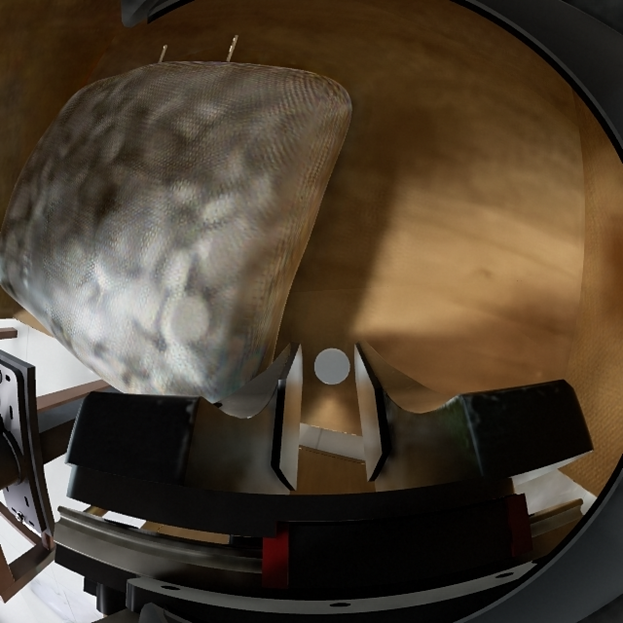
### What's the range from the camera to the point at (245, 301), in centimetres? Answer in JSON.
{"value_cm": 11.4}

### What's the range from the camera to the point at (363, 478), in centimetres? Answer in JSON.
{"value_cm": 49.0}

### What's the range from the camera to the point at (324, 158), in centimetres? Answer in JSON.
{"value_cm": 13.3}

### What's the range from the camera to the point at (155, 101), in centimetres? Answer in JSON.
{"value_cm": 10.7}

### What's the range from the camera to the point at (74, 337), in centimetres? Answer in JSON.
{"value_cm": 11.0}

### What's the range from the camera to the point at (62, 407), in centimetres? Answer in JSON.
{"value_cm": 31.5}

### distance from camera to the point at (446, 536), in centimetres? Answer in JSON.
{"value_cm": 2.7}

